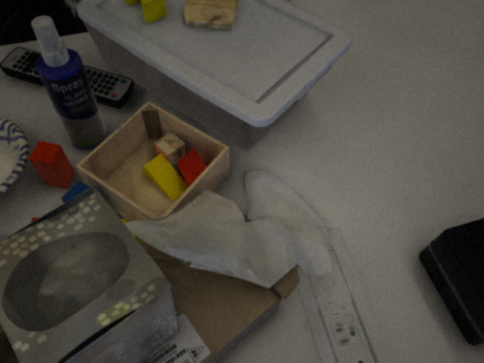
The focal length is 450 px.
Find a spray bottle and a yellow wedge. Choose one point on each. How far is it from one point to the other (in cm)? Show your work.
Spray bottle: at (83, 111), depth: about 56.0 cm
Yellow wedge: at (157, 174), depth: about 57.7 cm
Difference across the image: about 11.9 cm
Depth difference = 57.7 - 56.0 = 1.7 cm
Total distance = sqrt(difference across the image^2 + depth difference^2) = sqrt(11.9^2 + 1.7^2) = 12.0 cm
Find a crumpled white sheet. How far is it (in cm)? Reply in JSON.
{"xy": [209, 240], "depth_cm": 46.1}
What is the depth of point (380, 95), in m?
0.691
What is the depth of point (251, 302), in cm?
45.9
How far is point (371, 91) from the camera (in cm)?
69.5
